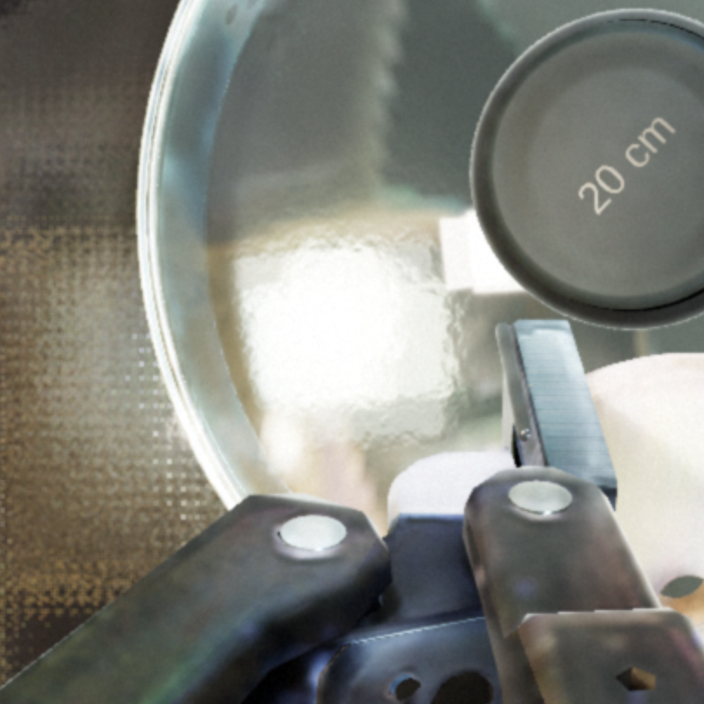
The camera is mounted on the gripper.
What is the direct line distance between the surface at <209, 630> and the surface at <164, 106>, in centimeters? about 22.6 centimetres
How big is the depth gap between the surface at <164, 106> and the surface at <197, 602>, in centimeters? about 21.1 centimetres
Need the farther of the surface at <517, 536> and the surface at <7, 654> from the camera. the surface at <7, 654>
